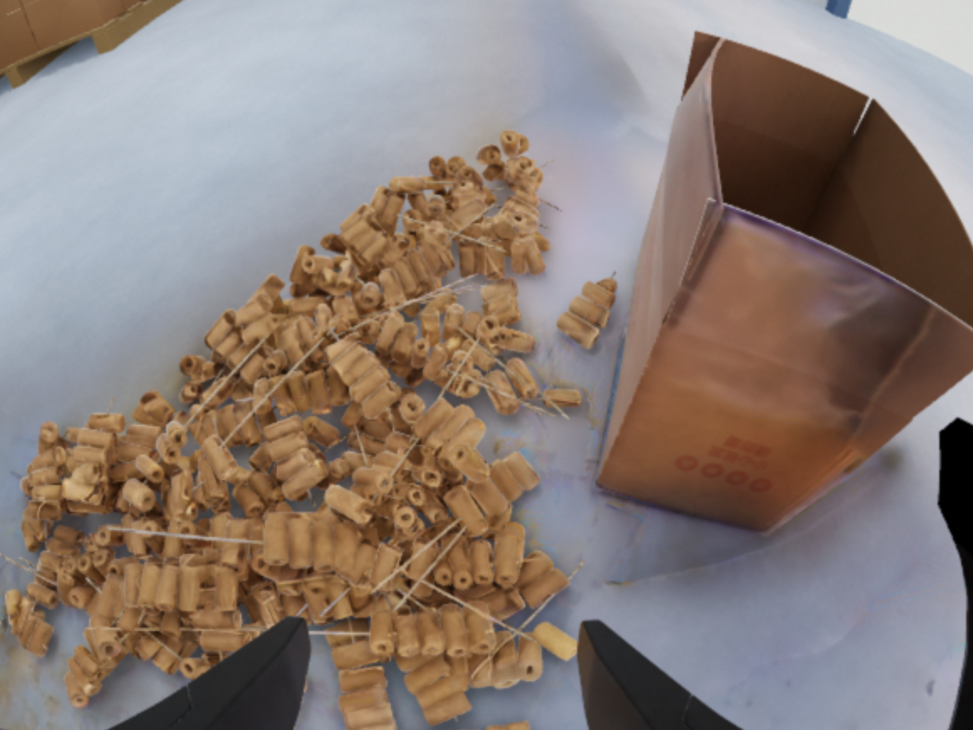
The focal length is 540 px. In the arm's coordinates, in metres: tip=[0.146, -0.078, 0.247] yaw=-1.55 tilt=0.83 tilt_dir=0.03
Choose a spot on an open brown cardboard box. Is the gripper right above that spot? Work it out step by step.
Open brown cardboard box: at (780, 244)
Going straight down, the gripper lands at: (464, 699)
Error right in the image ≈ 0.163 m
Error up in the image ≈ 0.182 m
Image right, in the arm's axes = (cos(yaw), sin(yaw)) = (cos(-1.55), sin(-1.55)) = (0.021, -1.000)
Image up, in the arm's axes = (-sin(yaw), cos(yaw)) = (1.000, 0.021)
Move = error right × image right + error up × image up = 0.163 × (0.021, -1.000) + 0.182 × (1.000, 0.021) = (0.185, -0.159) m
Target = tip + move = (0.146, -0.078) + (0.185, -0.159) = (0.331, -0.237) m
Length of the move = √(0.185² + (-0.159)²) = 0.244 m
Lined up (within 0.02 m)? 0.244 ≥ 0.02, so no
